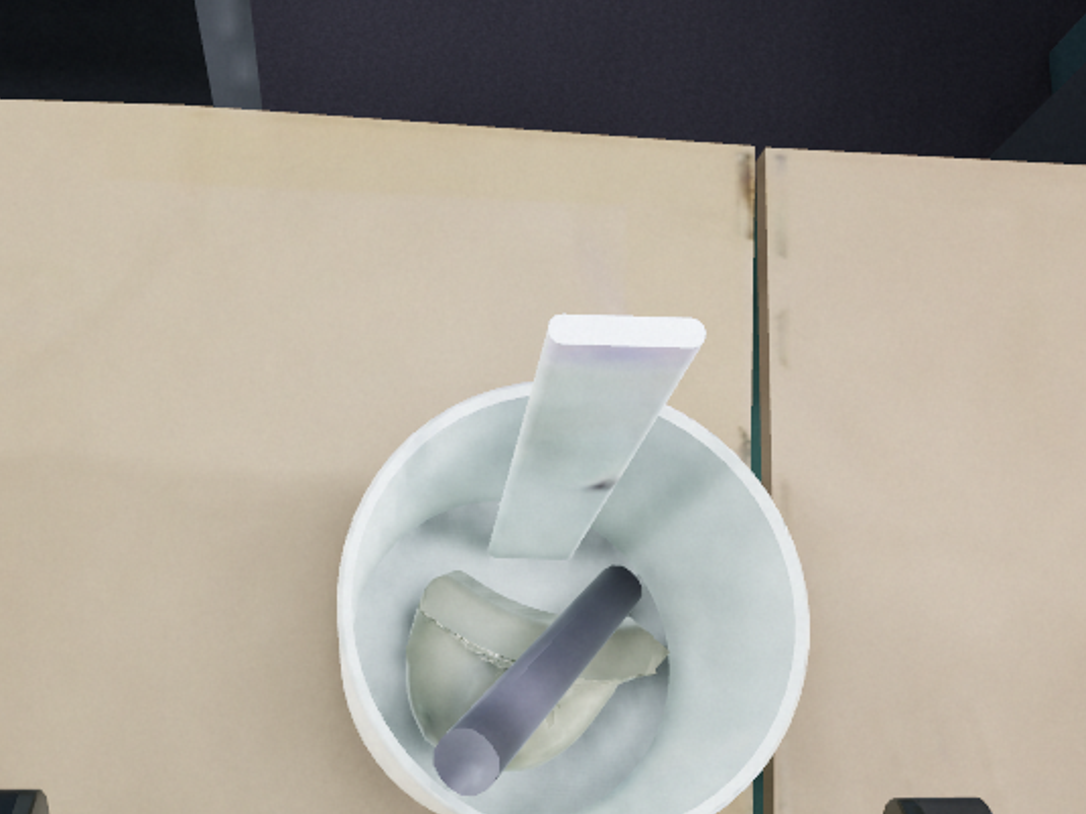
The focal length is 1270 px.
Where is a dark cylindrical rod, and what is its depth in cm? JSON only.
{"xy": [526, 681], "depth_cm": 23.3}
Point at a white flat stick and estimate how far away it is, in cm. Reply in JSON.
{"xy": [577, 461], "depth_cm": 21.8}
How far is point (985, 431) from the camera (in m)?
0.324
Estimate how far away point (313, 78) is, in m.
1.169
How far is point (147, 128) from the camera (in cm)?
33.5
